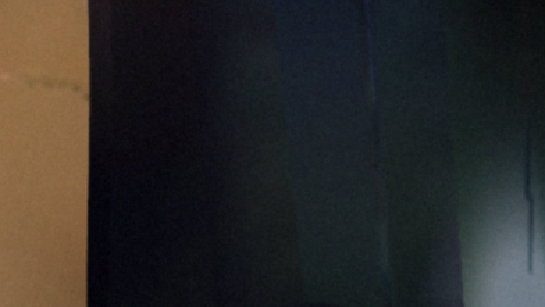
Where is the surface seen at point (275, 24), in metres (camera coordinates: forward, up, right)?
(0.089, 0.011, 0.000)

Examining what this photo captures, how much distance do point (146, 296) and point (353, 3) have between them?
0.111 feet

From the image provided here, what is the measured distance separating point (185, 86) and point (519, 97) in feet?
0.10

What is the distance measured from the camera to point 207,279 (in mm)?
98

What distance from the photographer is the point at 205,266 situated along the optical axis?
9.7 centimetres

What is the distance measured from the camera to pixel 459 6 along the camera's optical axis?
8.6 cm

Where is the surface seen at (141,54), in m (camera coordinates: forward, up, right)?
(0.088, 0.009, -0.011)

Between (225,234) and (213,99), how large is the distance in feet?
0.04

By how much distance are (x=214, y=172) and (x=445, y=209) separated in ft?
0.07

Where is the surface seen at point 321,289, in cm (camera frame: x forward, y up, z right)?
(9.5, -1.3, 0.5)

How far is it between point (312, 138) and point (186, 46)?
0.046 feet

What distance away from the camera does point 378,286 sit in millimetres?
92

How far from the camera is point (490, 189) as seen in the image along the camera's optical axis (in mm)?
91

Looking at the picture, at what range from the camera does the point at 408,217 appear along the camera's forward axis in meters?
0.09

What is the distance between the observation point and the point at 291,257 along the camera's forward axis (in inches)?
3.70

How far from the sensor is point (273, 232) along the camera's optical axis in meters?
0.09

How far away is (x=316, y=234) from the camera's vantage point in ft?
0.31

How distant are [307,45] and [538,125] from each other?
0.071ft
